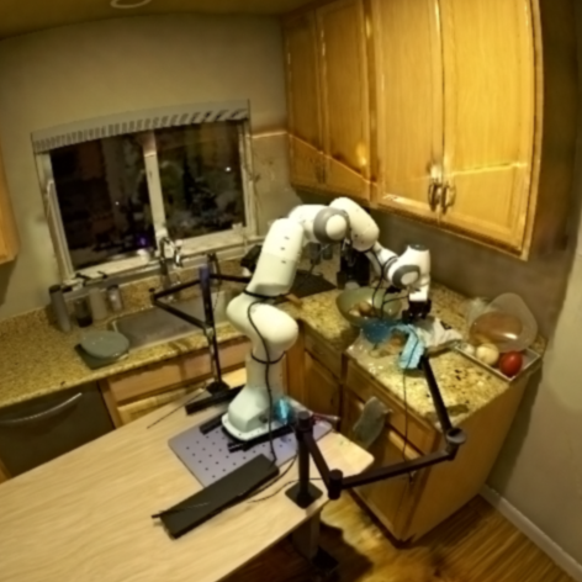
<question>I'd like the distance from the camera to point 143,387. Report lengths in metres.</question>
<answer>1.56 m</answer>
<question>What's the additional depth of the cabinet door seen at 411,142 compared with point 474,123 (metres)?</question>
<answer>0.27 m</answer>
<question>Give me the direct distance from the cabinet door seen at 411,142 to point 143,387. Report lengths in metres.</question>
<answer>1.49 m</answer>
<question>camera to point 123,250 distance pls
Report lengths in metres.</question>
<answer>1.97 m</answer>
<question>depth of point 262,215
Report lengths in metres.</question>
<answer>2.25 m</answer>
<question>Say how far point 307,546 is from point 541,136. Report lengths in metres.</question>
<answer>1.71 m</answer>
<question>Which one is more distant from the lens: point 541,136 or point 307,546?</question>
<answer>Point 307,546</answer>
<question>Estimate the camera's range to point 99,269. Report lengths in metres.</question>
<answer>1.91 m</answer>
